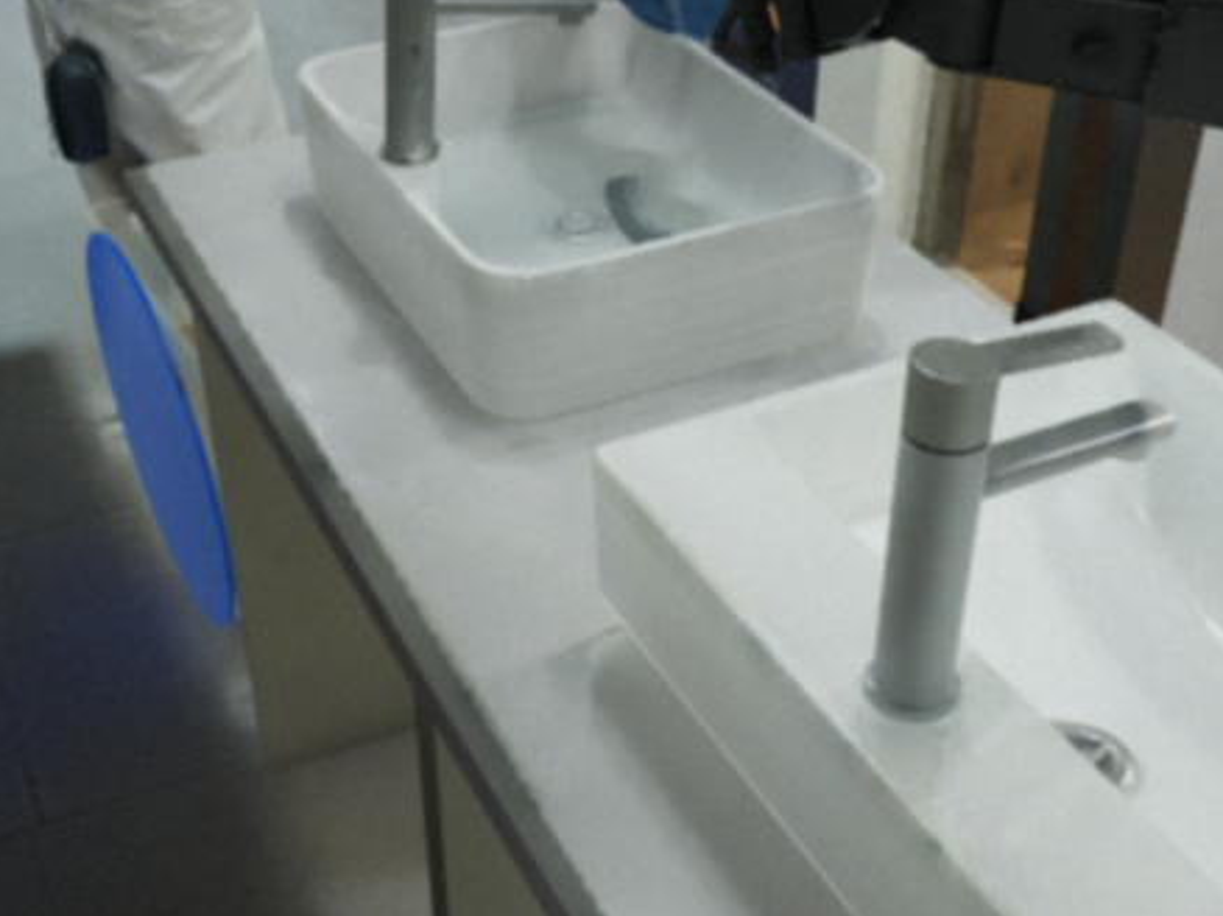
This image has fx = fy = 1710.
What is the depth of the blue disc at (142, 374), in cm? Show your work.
Actual size ≈ 53.2 cm
Edges: (95, 231), (227, 627)
Apparent size = sqrt((227 - 95)^2 + (627 - 231)^2) = 417 px
Distance = focal length * actual size / apparent size = 1710 * 53.2 / 417 = 218.2 cm
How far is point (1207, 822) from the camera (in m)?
0.953
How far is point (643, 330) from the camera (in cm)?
134.2
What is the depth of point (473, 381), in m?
1.347
